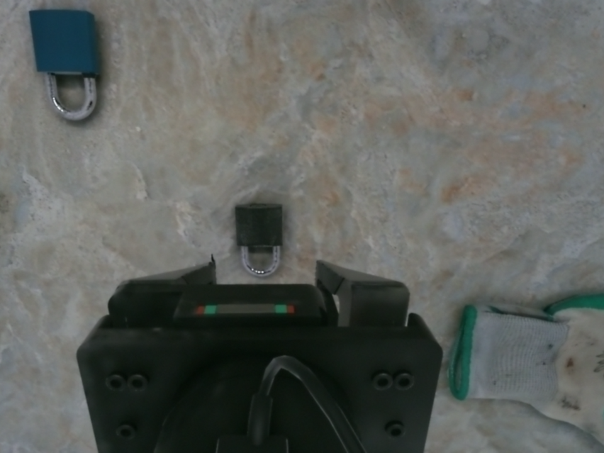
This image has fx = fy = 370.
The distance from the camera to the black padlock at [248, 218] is 25 cm.
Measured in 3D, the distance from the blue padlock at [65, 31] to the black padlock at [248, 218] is 16 cm.
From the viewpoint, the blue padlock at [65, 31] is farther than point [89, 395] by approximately 11 cm.
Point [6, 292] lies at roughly 27 cm from the camera.
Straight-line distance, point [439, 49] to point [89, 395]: 25 cm.
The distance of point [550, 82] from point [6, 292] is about 40 cm.
